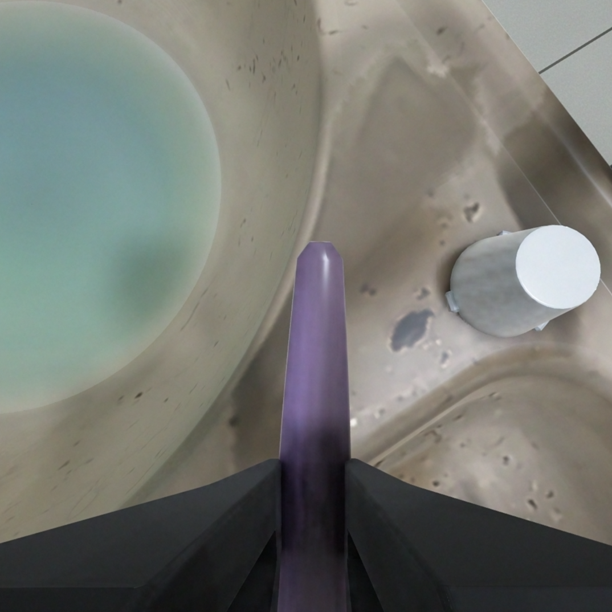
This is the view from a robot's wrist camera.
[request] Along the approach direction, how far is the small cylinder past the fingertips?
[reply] 6.5 cm.
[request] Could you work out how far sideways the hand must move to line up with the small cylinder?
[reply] Right 5.6 cm.
